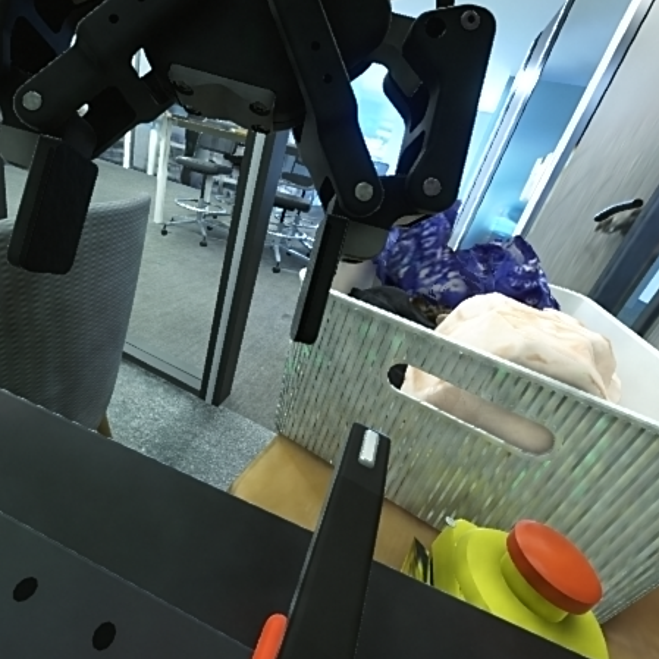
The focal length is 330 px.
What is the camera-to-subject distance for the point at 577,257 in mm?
1358

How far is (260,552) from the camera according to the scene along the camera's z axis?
0.422 feet

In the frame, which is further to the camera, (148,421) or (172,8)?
(148,421)

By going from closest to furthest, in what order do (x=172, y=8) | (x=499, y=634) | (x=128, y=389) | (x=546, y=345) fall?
1. (x=172, y=8)
2. (x=499, y=634)
3. (x=546, y=345)
4. (x=128, y=389)

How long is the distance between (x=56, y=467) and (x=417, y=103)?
0.188 meters

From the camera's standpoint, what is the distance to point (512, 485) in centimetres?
25.8

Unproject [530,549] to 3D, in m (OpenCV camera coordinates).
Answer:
(0.089, 0.099, 0.191)

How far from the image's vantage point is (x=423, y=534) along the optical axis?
11.40 inches

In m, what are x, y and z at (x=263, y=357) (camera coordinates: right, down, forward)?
(-0.358, 0.114, 1.631)

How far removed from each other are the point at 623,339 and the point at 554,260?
1321mm

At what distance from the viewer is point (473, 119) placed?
0.093 m

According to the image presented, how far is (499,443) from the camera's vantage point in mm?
247

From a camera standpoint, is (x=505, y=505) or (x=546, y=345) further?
(x=505, y=505)

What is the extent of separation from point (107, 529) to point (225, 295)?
100.4 cm

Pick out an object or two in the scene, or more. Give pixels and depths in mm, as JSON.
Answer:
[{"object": "peach clothing", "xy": [573, 345], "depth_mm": 243}]

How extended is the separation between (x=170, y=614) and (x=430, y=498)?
0.739ft

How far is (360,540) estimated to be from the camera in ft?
0.358

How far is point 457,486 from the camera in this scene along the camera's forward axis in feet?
0.900
